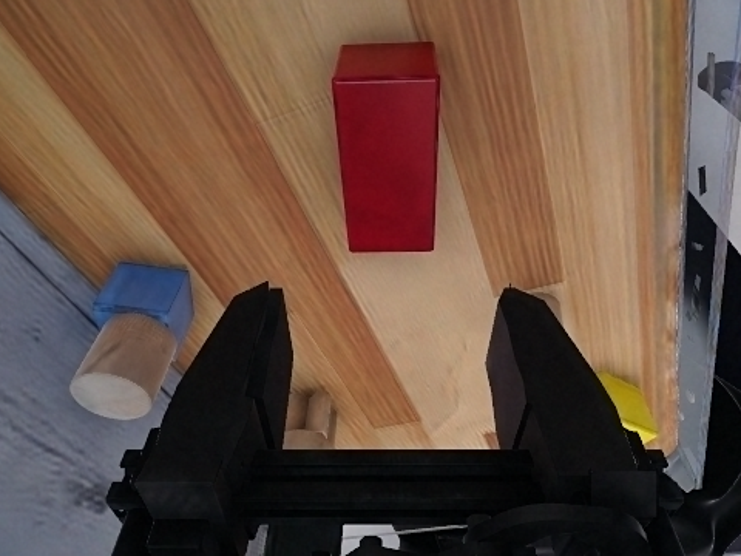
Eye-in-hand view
The Euclidean distance from the gripper fingertips to the cylinder is 114mm.
Lining my fingers up with the blue cube takes a sideways move of 87mm to the left.
Counting only the direction the gripper points, the blue cube is ahead of the jaw tips by 63mm.
Depth-wise, along the approach, pixel [275, 19] lies in front of the fingers by 80mm.
Compared with the fingertips, pixel [264, 81] sits off to the side by 41mm to the left.
To line up with pixel [275, 19], the gripper must shift left.
